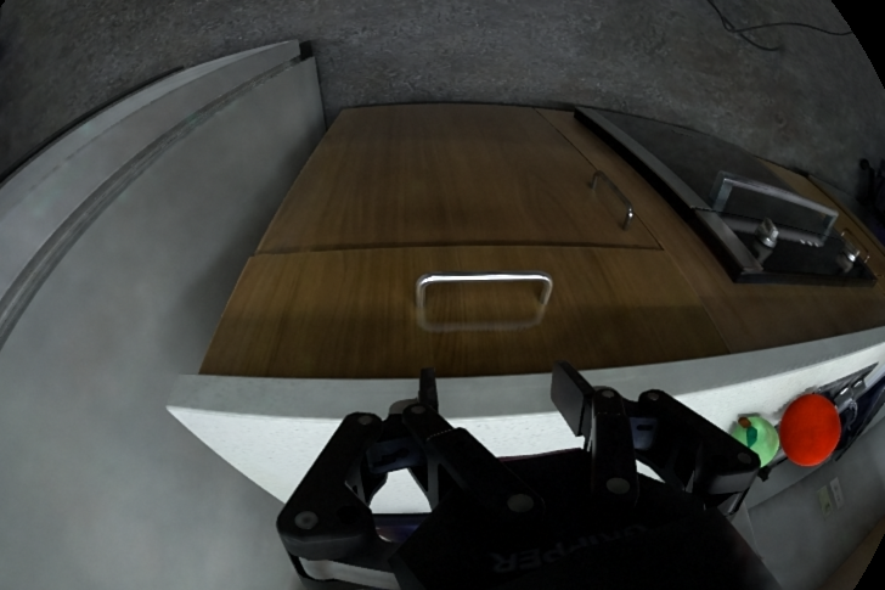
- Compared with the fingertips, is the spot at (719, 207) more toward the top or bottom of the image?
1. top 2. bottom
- 1
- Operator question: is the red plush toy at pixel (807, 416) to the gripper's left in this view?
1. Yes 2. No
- 2
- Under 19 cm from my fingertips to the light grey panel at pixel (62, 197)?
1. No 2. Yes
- 1
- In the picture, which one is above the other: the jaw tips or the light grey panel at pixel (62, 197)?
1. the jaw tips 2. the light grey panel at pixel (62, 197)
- 2
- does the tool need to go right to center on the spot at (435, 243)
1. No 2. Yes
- 1
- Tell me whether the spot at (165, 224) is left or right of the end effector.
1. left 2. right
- 1
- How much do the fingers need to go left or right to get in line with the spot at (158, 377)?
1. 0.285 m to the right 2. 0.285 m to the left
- 2
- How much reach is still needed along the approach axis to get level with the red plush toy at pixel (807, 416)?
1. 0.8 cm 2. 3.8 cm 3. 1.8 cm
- 3
